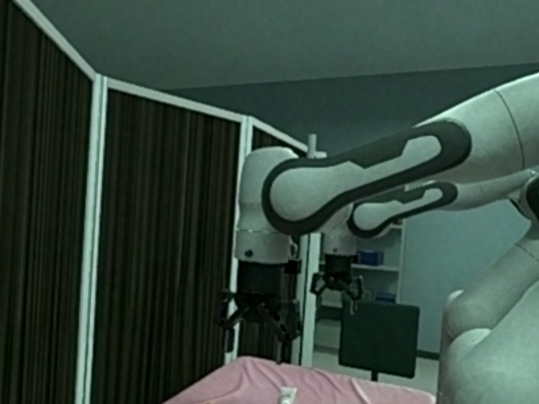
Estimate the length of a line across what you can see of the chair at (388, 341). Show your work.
Real size ≈ 37.7 cm
Opposite edges: (339, 338), (417, 344)
Size in the image = sqrt((417 - 339)^2 + (344 - 338)^2) = 78 px
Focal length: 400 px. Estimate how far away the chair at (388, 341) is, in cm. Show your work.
Depth = focal length * real size / size in the image = 400 * 37.7 / 78 = 193.3 cm
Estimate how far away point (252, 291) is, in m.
0.61
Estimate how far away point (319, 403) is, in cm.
120.8
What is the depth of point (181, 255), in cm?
165.0
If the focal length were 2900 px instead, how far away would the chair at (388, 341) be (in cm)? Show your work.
Depth = focal length * real size / size in the image = 2900 * 37.7 / 78 = 1401.7 cm
